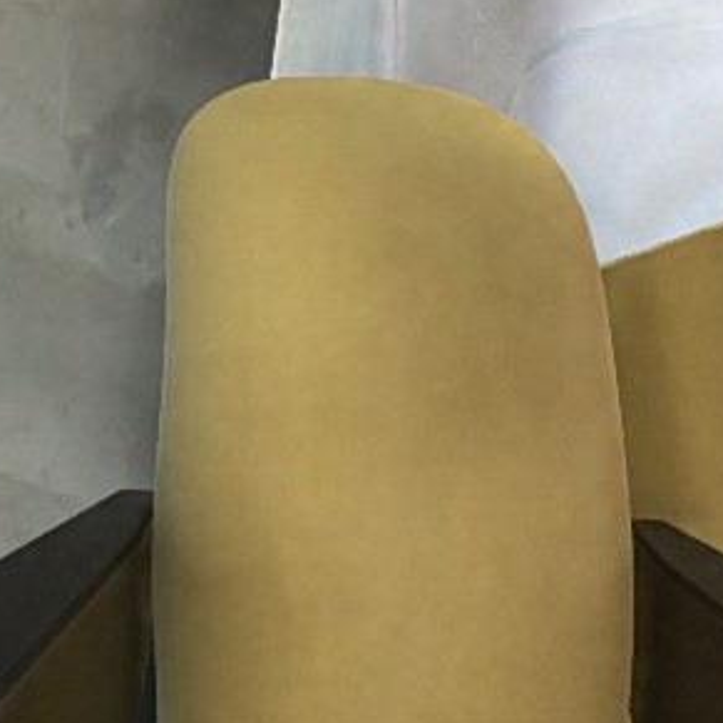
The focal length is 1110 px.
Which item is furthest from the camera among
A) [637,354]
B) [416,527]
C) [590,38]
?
[590,38]

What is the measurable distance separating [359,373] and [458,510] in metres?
0.01

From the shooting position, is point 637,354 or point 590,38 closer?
point 637,354

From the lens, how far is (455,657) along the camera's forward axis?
0.289ft

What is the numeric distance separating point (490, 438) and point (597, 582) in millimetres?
16

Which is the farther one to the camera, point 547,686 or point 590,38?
point 590,38

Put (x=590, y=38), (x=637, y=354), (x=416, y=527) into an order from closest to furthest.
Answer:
(x=416, y=527) → (x=637, y=354) → (x=590, y=38)

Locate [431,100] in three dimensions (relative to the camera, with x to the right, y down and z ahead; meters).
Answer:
(0.006, -0.023, 0.095)

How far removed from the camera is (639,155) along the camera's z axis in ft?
0.51

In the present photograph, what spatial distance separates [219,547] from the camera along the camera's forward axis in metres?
0.09

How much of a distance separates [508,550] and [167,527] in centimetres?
2.9

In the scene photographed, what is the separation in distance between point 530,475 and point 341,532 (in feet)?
0.05

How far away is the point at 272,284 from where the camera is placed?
8.9cm

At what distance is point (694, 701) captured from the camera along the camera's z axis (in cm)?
9.0

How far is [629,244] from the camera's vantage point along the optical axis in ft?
0.52

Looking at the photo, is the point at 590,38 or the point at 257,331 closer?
the point at 257,331

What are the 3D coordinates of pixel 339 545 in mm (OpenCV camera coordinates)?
(-2, 14, 87)

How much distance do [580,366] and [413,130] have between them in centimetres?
2.4

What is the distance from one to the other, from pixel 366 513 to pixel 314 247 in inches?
0.83

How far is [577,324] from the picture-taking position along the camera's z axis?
9.3 centimetres

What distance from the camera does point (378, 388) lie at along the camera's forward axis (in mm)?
87

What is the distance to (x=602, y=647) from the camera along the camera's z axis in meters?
0.09

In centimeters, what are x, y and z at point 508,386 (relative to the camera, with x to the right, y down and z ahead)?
(1.1, 0.2, 8.9)
